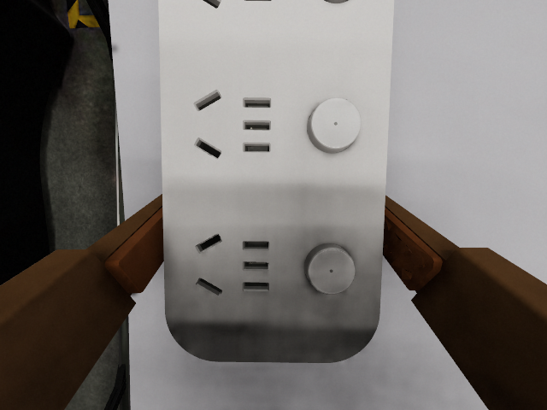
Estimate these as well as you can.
What is the distance between the camera and the white power strip at pixel [244, 195]? Round it. Don't use digits. Answer: Five centimetres
Tell me how far into the scene the spot at [298, 387] sits, measured from the camera. Round it. Don't use digits. Answer: Nine centimetres
How far off is the spot at [305, 384] from whoever took this picture? Round it. Don't use digits. Answer: Nine centimetres
